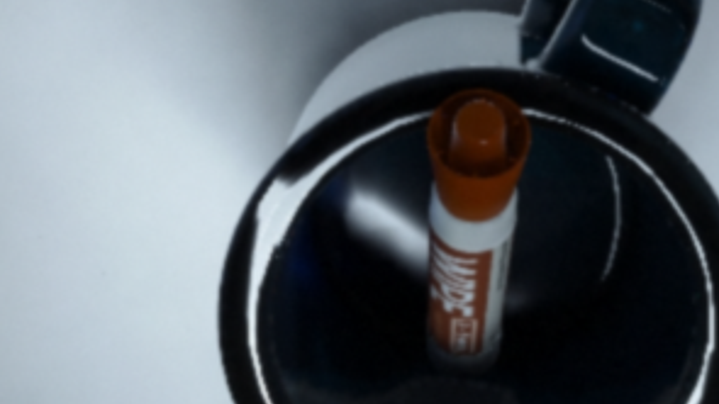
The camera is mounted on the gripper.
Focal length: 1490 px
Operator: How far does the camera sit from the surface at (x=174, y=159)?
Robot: 38.0 cm
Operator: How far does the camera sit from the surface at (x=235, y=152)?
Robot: 37.9 cm
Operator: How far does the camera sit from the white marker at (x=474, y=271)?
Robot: 30.2 cm
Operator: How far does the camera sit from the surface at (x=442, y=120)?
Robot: 27.0 cm
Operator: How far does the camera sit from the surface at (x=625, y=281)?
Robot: 36.2 cm
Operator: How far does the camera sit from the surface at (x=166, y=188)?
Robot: 38.3 cm
